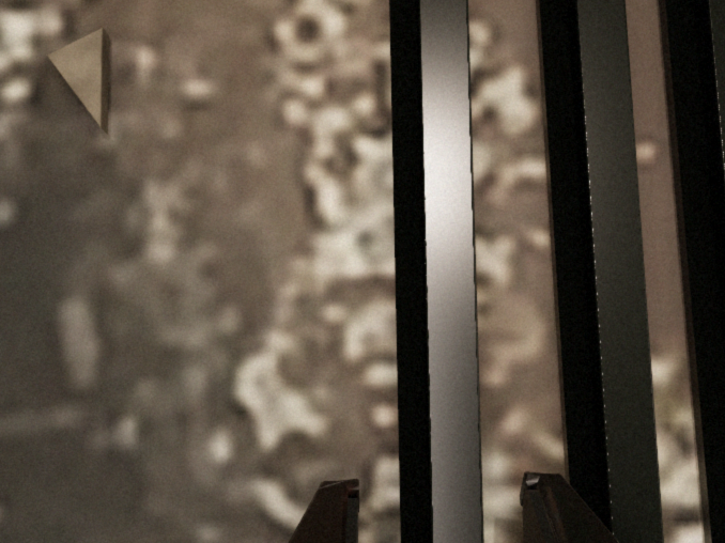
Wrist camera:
How far must the arm move sideways so the gripper is aligned with the small beige triangular offcut @ (79, 74)? No need to be exact.

left: 2 inches

Give the depth of the long dark strip @ (421, 29) relative to the camera. No need to be exact.

about 6 inches

Give the straight-line distance between point (680, 118) and the tool tip. No need to be exact.

about 3 inches

